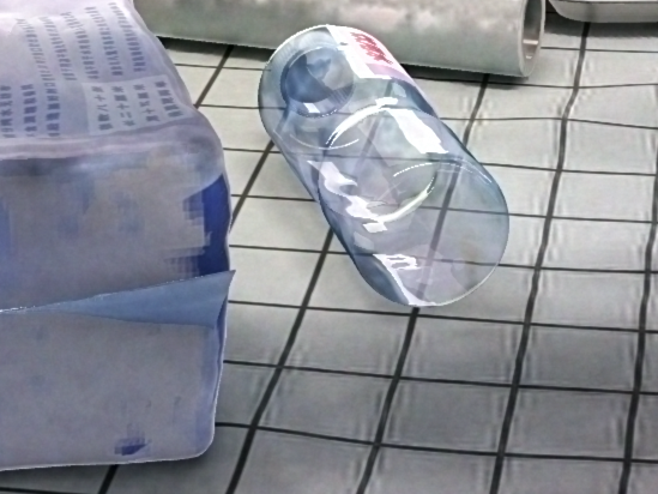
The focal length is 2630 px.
From this photo, how wide is the clear plastic water bottle at (336, 128), in meters? Round it. Answer: ~0.05 m
How far away does the clear plastic water bottle at (336, 128) sit from the point where this was shot, in meters? Round it. Answer: ~0.93 m
